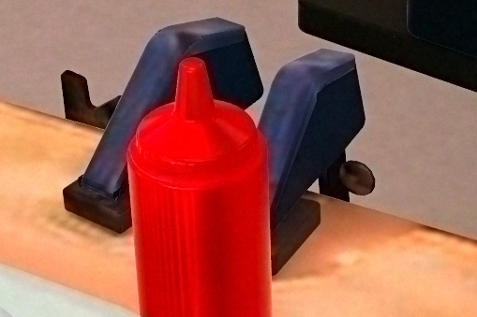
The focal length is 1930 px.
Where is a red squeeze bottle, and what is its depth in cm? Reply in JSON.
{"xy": [206, 203], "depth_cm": 46.7}
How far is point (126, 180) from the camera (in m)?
0.598
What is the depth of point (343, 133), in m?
0.609
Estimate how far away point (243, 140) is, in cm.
46.8
